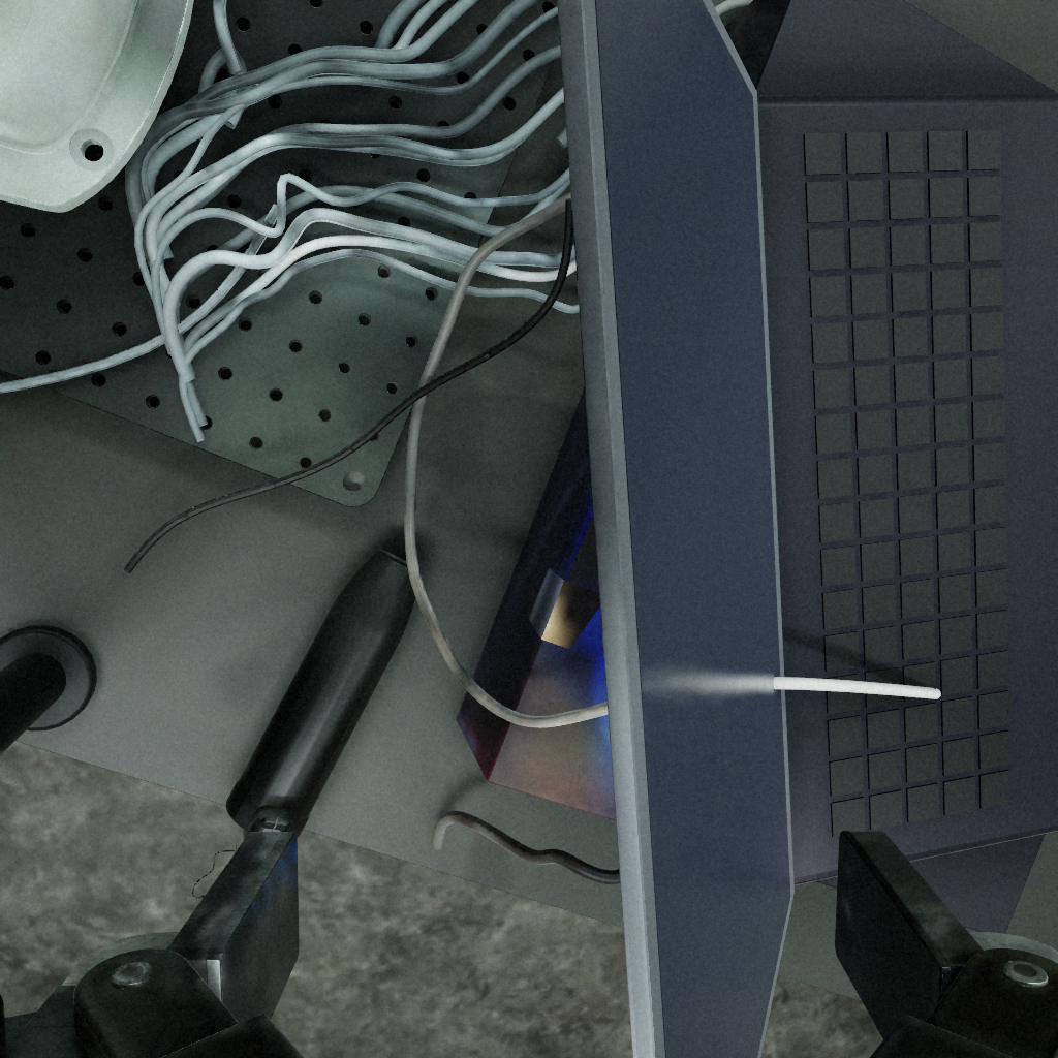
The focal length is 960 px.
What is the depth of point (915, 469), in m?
0.415
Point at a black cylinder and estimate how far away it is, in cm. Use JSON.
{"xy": [370, 598], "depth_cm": 46.6}
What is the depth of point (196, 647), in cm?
48.5
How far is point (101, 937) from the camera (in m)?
1.429
